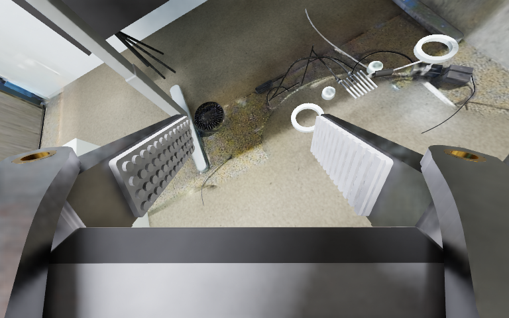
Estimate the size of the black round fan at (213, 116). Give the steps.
Physical span ~ 17.9 cm
Edges: (194, 116), (225, 116)
Apparent span = 225 - 194 = 31 px
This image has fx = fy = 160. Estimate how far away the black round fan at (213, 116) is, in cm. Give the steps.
Distance = focal length * physical span / apparent span = 160 * 17.9 / 31 = 92.4 cm
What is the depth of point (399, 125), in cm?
71.3
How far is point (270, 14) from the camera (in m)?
1.126
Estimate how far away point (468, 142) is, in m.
0.636
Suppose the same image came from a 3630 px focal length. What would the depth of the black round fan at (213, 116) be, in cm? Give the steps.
Distance = focal length * physical span / apparent span = 3630 * 17.9 / 31 = 2096.0 cm
